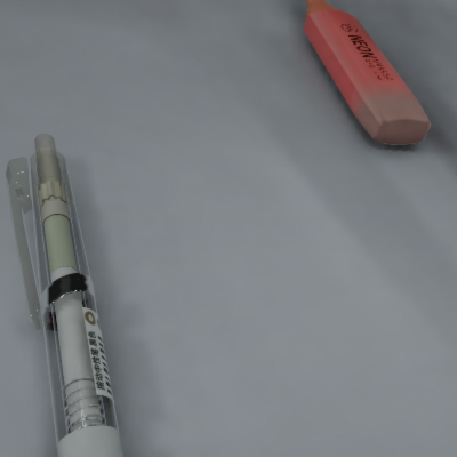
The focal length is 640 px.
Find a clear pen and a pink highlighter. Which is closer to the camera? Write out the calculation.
Clear pen: at (86, 395), depth ≈ 12.0 cm
Pink highlighter: at (368, 91), depth ≈ 23.2 cm
Comparison: 12.0 < 23.2
Answer: clear pen
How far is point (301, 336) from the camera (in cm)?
15.8
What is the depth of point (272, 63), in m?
0.26
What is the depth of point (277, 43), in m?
0.27
